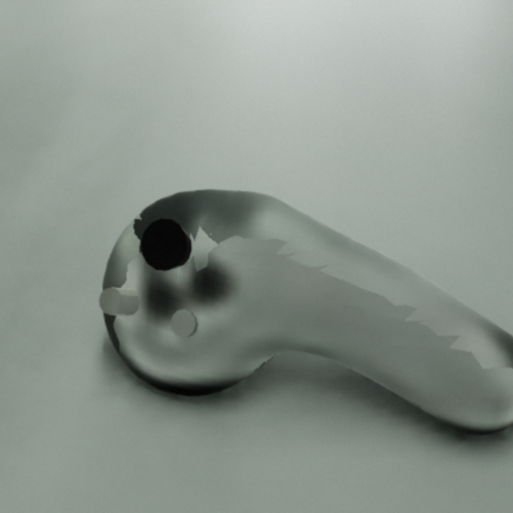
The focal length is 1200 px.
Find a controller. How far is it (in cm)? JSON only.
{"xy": [198, 319], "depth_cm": 33.9}
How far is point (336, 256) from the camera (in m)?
0.329
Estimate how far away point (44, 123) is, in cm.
51.2
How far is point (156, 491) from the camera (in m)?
0.321
